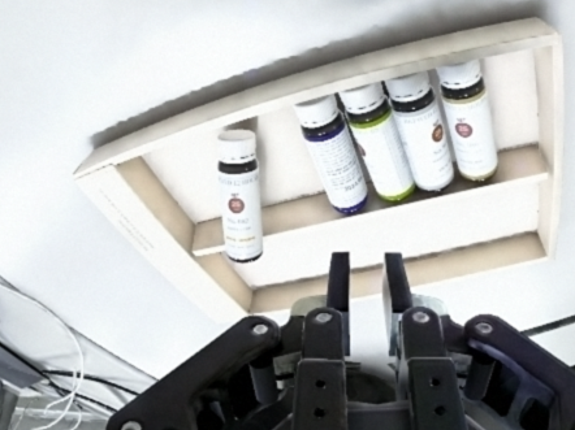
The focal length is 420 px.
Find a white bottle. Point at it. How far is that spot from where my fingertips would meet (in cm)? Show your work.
Where the fingertips would meet: at (365, 273), depth ~ 16.7 cm
White bottle: at (242, 248), depth ~ 24.5 cm
Forward = object depth - fingertip depth = 24.5 - 16.7 = 7.8 cm
Right of the fingertips ~ -7.0 cm
Down from the fingertips ~ -0.2 cm
Distance = sqrt(forward**2 + right**2 + down**2) = sqrt(7.8**2 + (-7.0)**2 + (-0.2)**2) = 10.5 cm
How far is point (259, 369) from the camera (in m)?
0.109
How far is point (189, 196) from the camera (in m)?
0.275
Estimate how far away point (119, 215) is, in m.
0.249
